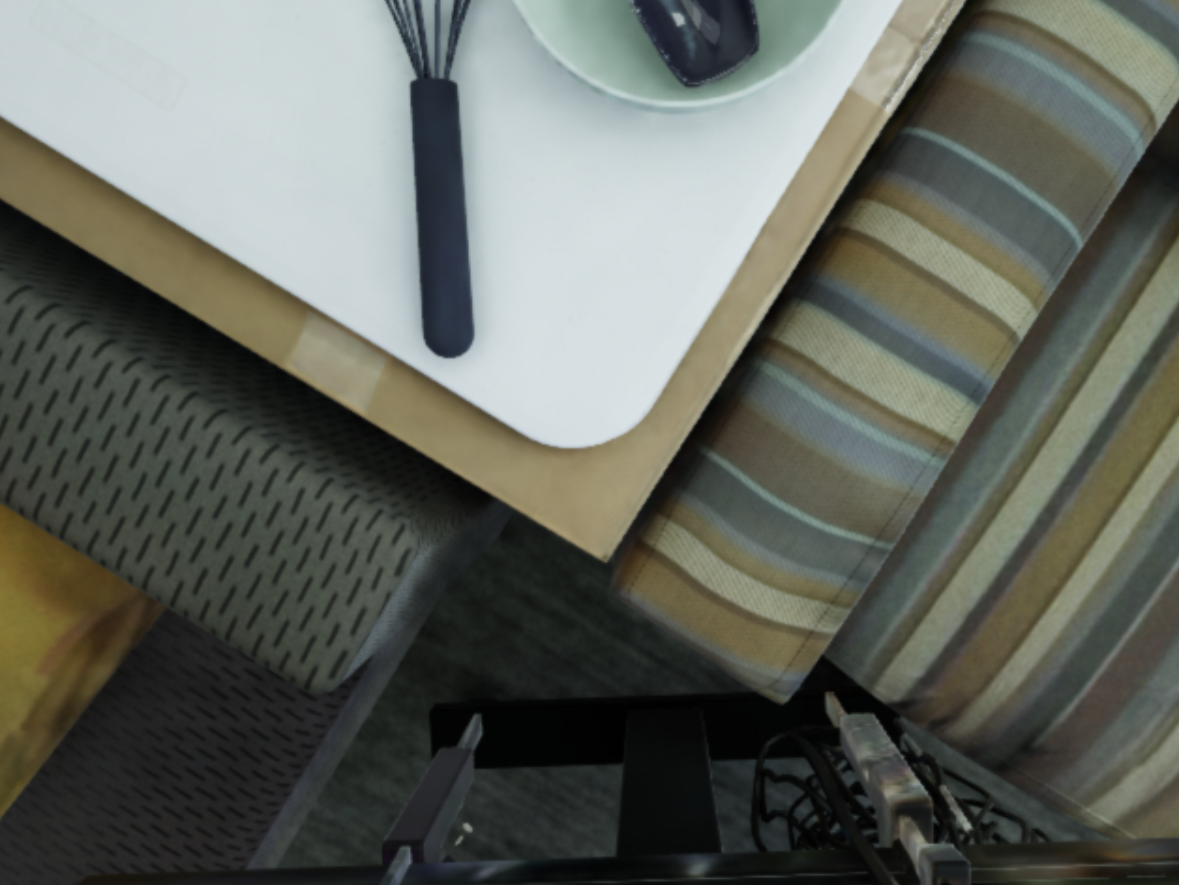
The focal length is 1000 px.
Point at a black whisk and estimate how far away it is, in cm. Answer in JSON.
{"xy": [439, 135], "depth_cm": 44.7}
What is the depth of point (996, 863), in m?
0.450
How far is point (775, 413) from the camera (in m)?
0.543
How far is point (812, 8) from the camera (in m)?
0.433
